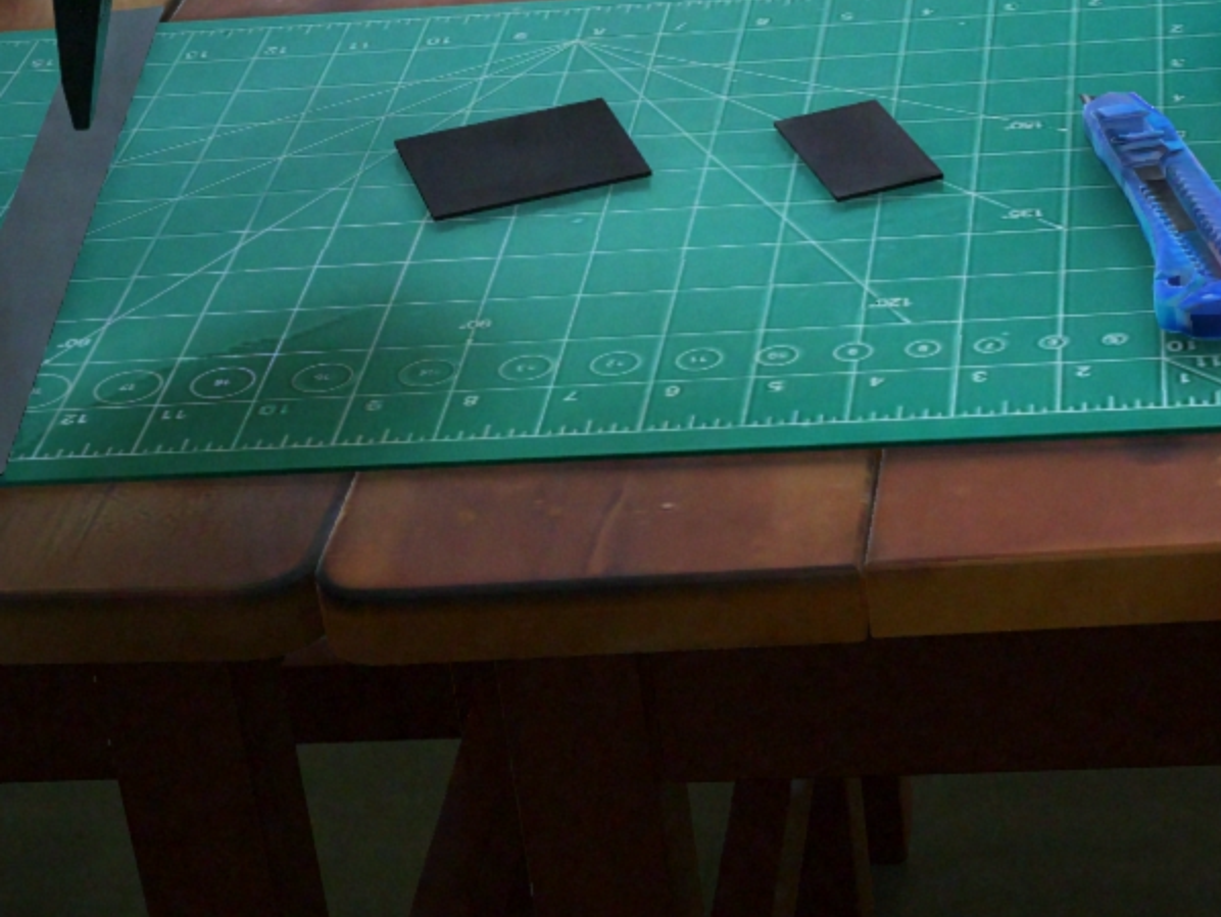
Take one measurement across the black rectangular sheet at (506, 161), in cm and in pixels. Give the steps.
Actual span ≈ 6.3 cm
Edges: (412, 181), (628, 136)
Apparent span = √((628 − 412)² + (181 − 136)²) = 221 px
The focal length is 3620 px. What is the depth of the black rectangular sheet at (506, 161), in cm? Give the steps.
Distance from the camera = focal length × actual span / apparent span = 3620 × 6.3 / 221 = 103.2 cm
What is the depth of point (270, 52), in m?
1.13
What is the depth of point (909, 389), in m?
0.89
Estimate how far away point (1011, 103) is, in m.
1.03
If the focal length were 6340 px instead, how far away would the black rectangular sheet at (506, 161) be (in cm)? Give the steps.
Distance from the camera = focal length × actual span / apparent span = 6340 × 6.3 / 221 = 180.7 cm
